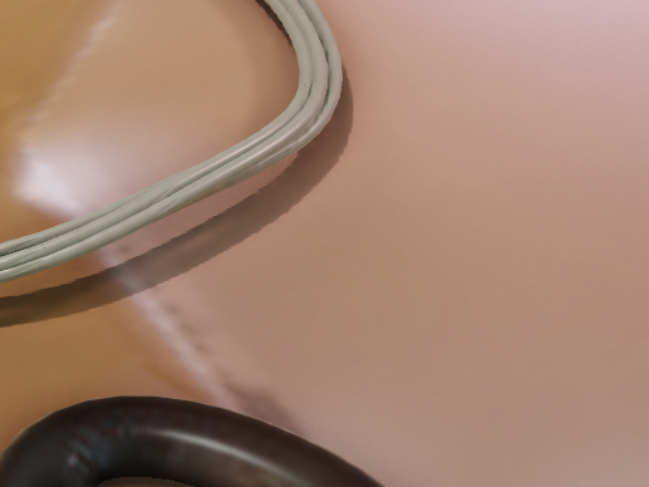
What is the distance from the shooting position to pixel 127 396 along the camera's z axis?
1.295 feet

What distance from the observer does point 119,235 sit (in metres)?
0.42

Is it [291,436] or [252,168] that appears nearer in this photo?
[291,436]

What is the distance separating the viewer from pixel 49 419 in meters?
0.39

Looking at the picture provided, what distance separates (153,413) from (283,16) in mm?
91

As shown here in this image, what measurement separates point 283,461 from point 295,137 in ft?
0.21

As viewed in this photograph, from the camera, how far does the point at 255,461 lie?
38.6 cm

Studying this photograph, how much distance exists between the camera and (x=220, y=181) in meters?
0.43

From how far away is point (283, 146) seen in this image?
17.10 inches

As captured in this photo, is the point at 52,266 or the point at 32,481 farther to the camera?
the point at 52,266

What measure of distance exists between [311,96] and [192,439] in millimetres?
72

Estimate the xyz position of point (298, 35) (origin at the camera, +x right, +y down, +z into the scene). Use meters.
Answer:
(-0.004, -0.029, 0.459)

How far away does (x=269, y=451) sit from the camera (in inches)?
15.21

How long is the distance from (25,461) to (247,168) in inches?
2.48

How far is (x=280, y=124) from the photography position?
0.44m

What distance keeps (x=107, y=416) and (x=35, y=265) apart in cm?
3.2

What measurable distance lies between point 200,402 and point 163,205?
0.04 meters

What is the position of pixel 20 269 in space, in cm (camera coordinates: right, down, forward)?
(-3.8, 0.3, 41.4)

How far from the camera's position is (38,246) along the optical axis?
415mm

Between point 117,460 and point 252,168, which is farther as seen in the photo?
point 252,168

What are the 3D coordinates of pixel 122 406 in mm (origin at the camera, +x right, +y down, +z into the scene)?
(-24, 19, 392)
